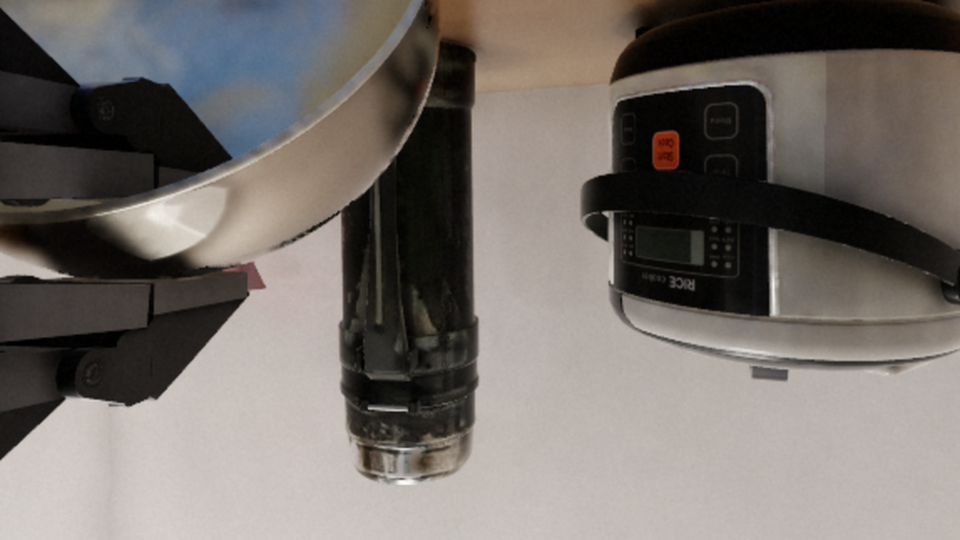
Robot, how far are your fingertips from the rice cooker near (808, 231)? No need to be exact. Use a full sentence.
=> Measured from the fingertips, the rice cooker near (808, 231) is 11 inches away.
